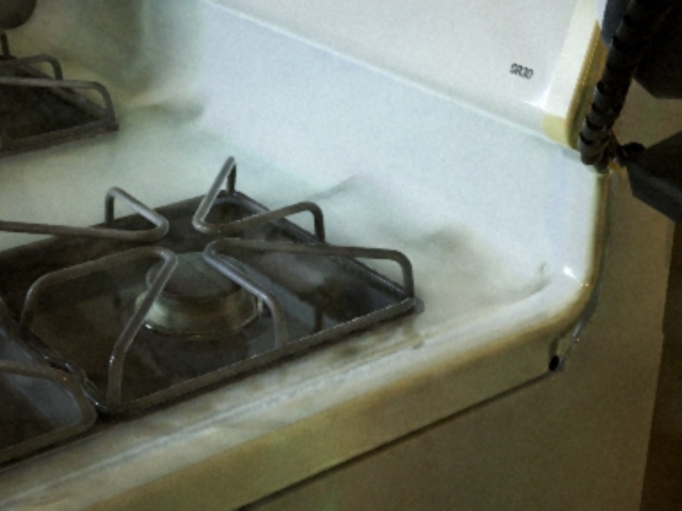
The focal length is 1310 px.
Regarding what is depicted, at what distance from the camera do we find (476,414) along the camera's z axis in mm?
769

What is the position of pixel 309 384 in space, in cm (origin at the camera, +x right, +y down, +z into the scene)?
(-1.7, 7.1, 72.6)

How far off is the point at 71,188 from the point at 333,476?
0.381 metres

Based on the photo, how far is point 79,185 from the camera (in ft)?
3.260

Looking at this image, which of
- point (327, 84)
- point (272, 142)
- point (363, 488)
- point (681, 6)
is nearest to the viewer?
point (681, 6)

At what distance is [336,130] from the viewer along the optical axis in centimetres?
98.1

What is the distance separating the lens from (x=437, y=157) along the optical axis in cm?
89.2

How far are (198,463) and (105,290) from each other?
10.23 inches

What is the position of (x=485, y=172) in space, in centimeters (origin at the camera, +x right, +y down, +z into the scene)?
(9.5, -5.4, 85.6)

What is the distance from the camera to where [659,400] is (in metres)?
1.098

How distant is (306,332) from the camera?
83.2cm

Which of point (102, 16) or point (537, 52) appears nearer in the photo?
point (537, 52)

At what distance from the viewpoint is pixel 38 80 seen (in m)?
1.090

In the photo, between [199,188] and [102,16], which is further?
[102,16]

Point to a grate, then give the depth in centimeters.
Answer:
[27, 369], 68.3 centimeters

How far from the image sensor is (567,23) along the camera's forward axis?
72.8 cm

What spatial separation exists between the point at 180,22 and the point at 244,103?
109 millimetres

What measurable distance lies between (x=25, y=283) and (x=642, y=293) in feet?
1.326
